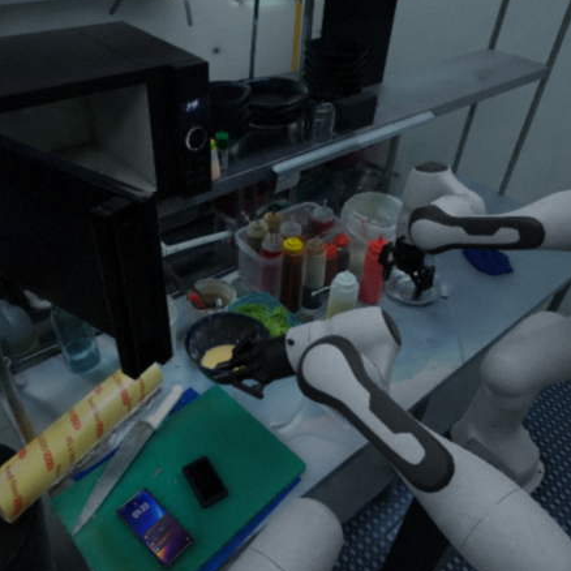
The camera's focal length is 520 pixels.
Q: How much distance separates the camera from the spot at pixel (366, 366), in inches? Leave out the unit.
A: 29.3
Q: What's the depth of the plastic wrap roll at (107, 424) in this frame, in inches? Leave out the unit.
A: 47.3
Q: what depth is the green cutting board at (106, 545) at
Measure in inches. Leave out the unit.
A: 40.8
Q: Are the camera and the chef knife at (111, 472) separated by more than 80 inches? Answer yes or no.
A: no
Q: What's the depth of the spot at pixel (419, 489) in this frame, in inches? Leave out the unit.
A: 24.9
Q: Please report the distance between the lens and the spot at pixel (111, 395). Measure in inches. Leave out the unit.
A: 48.1
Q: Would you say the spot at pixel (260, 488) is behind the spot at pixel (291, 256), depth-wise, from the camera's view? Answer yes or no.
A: no
